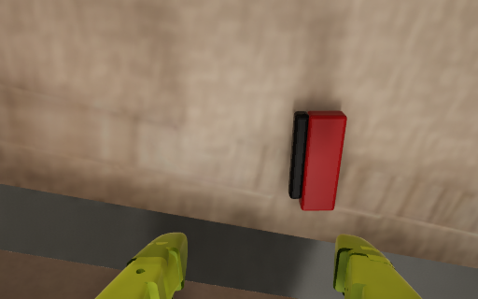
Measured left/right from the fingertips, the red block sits 23 mm right.
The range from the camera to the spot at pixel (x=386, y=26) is 96 mm.
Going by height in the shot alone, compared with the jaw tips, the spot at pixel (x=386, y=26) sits higher.
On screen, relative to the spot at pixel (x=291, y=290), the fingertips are higher.
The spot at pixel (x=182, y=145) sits 41 mm from the gripper's fingertips.
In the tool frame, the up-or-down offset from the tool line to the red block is 5 mm up.
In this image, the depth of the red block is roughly 106 mm.
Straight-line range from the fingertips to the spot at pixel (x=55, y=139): 70 mm.
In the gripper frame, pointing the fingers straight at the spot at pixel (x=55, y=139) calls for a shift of 60 mm left and 12 mm up.
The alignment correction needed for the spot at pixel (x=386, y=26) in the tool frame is 41 mm right and 46 mm up.
